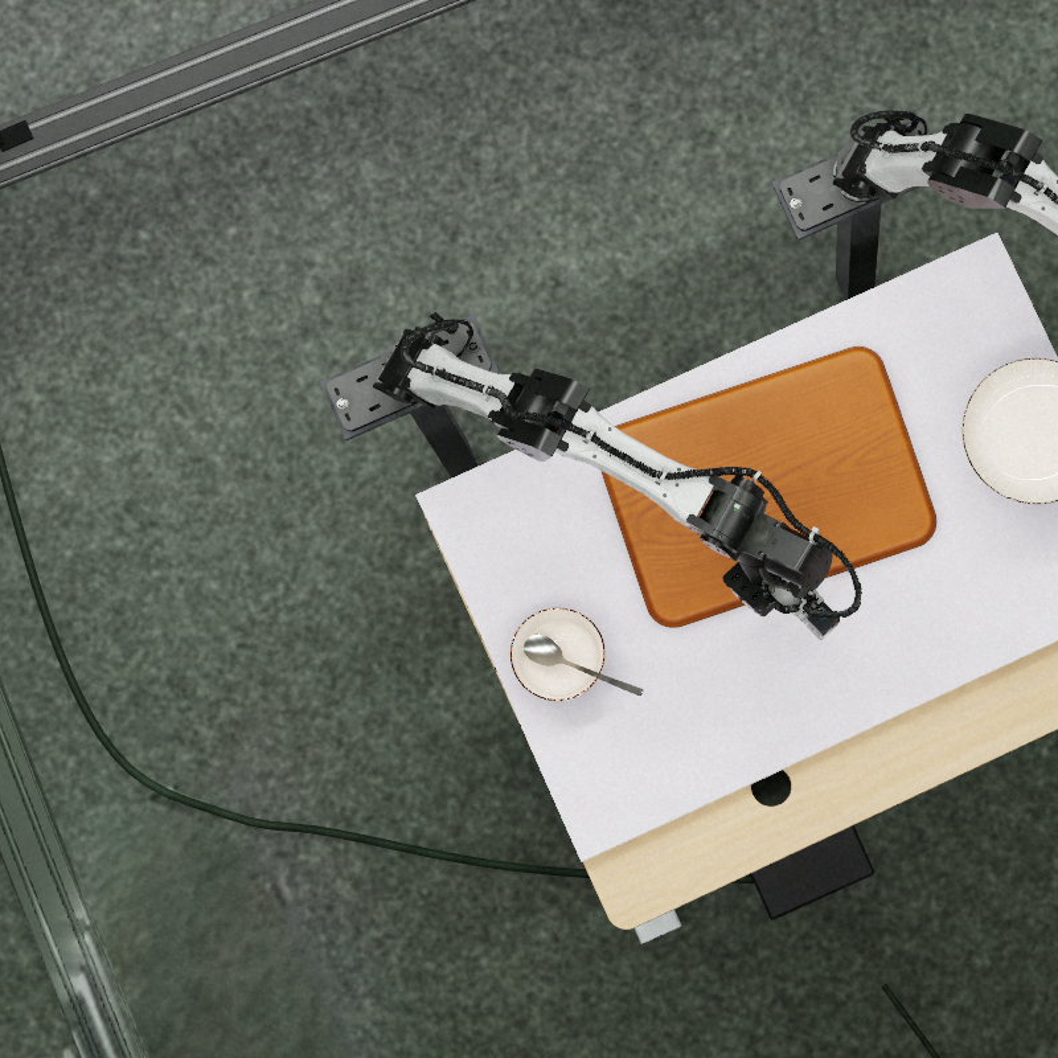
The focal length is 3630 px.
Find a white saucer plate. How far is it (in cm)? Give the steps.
Pixel: (1042, 413)
Endpoints: (1036, 358), (1036, 503)
Size in pixels = 503 - 358 = 145 px
True size ≈ 17.9 cm
Distance = focal length * true size / size in pixels = 3630 * 17.9 / 145 = 448.1 cm
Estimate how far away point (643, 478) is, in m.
4.154
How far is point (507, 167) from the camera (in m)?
5.240
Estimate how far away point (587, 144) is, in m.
5.243
